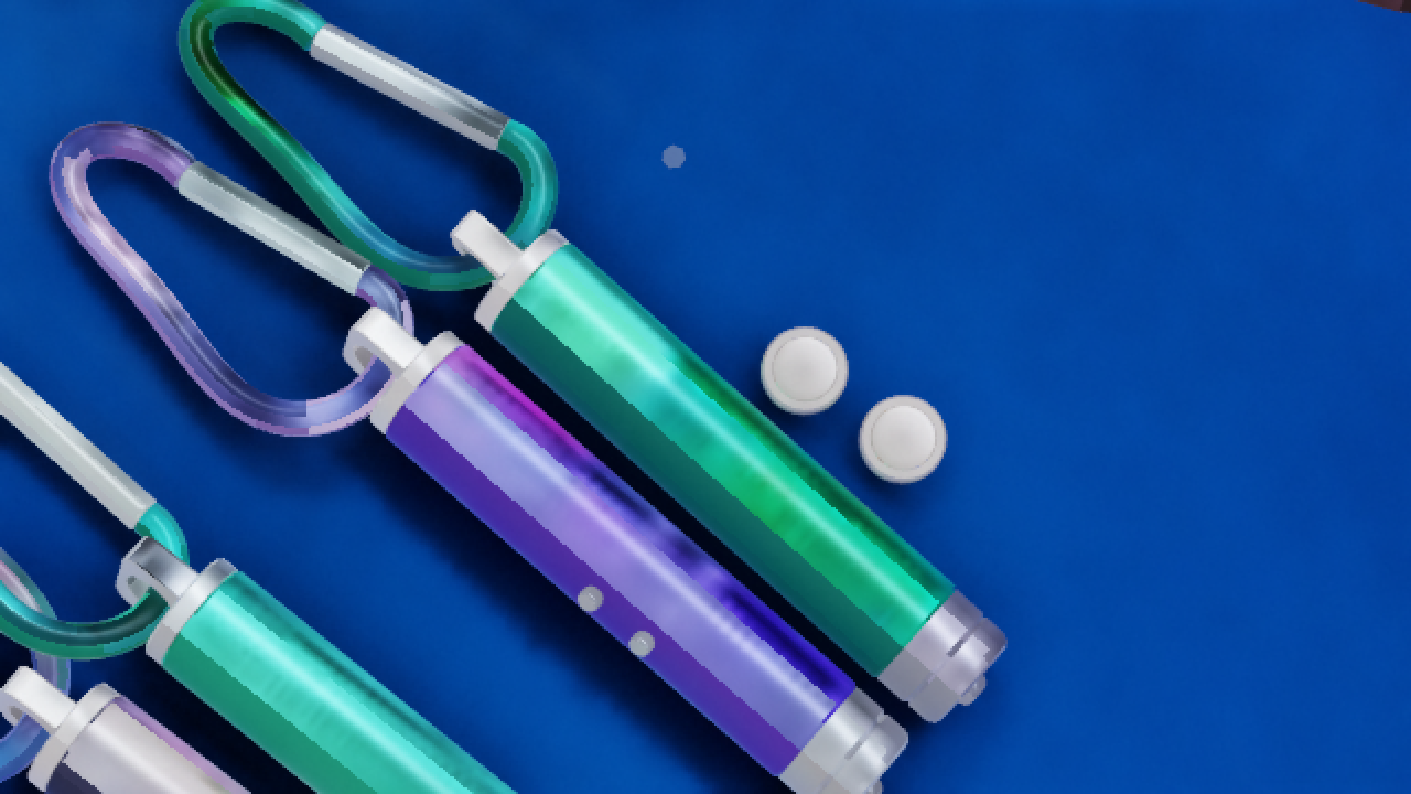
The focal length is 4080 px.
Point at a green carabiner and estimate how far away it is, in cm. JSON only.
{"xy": [62, 444], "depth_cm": 42.5}
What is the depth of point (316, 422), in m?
0.424
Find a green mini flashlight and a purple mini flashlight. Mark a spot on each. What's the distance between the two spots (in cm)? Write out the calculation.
Green mini flashlight: at (660, 400), depth ≈ 41.9 cm
Purple mini flashlight: at (777, 724), depth ≈ 41.6 cm
Gap in the image plane ≈ 3.5 cm
Depth gap = 41.9 - 41.6 = 0.3 cm
Distance = √(gap in the image plane² + depth gap²) = √(3.5² + 0.3²) = 3.5 cm
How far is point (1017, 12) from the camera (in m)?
0.439
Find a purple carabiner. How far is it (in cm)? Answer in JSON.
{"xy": [230, 395], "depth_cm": 42.5}
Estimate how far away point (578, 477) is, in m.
0.419
